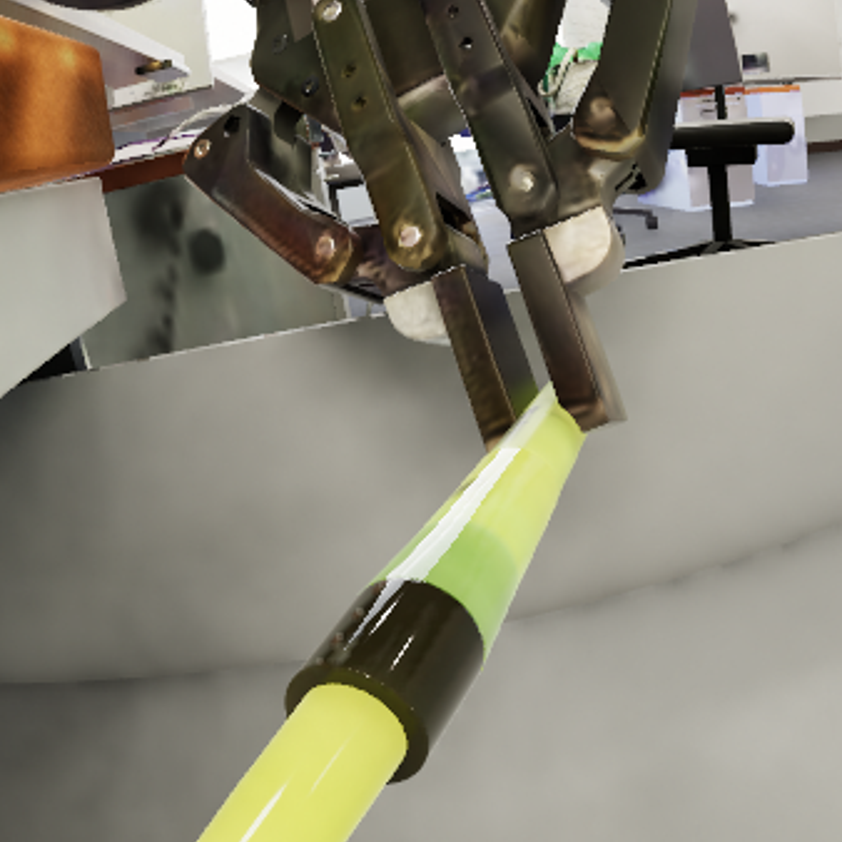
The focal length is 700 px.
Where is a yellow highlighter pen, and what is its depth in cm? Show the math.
Position in the image: (544, 432)
Edges: (519, 416), (577, 453)
Span in the image = √((577 − 519)² + (453 − 416)²) = 69 px
Actual span ≈ 1.1 cm
Depth = focal length × actual span / span in the image = 700 × 1.1 / 69 = 11.2 cm
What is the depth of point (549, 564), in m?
0.220
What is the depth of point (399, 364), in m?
0.194
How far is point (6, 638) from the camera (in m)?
0.197
